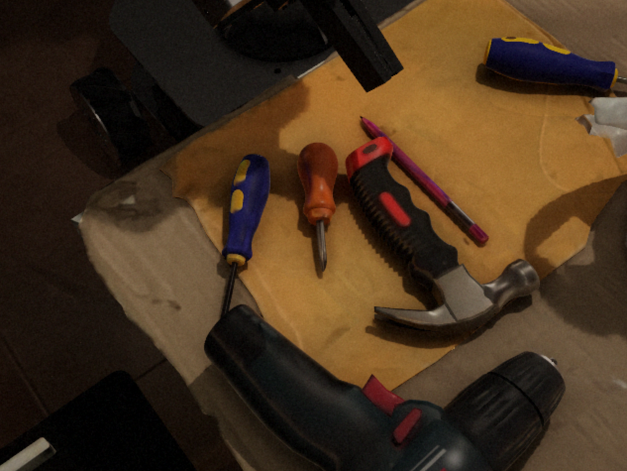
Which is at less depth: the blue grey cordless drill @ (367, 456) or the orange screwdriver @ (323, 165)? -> The blue grey cordless drill.
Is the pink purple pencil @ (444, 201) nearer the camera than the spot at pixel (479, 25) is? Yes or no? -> Yes.
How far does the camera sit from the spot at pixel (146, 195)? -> 635 mm.
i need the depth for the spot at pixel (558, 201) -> 611 mm.
